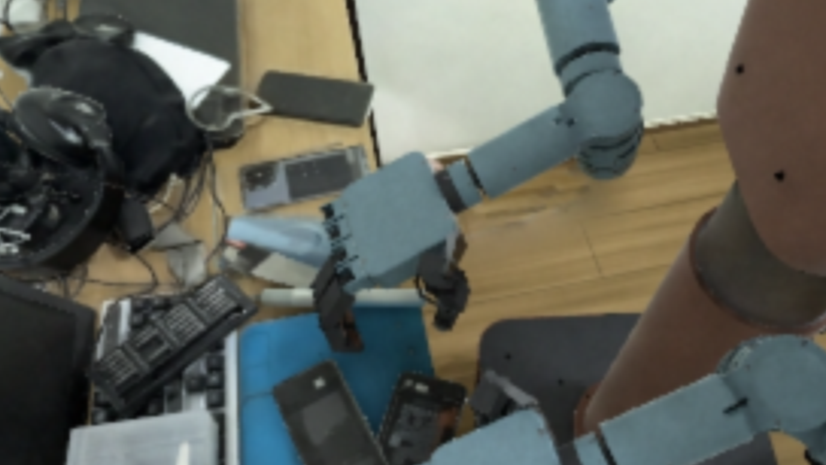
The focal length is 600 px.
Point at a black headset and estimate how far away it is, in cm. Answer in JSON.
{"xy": [71, 117], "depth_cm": 66.6}
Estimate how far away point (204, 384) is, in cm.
59.9
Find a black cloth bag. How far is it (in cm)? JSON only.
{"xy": [138, 77], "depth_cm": 75.6}
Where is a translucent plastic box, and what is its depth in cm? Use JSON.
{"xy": [101, 463], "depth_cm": 52.0}
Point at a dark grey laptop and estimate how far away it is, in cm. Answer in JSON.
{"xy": [211, 28], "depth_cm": 83.7}
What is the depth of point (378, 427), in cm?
60.5
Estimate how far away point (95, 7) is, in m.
0.854
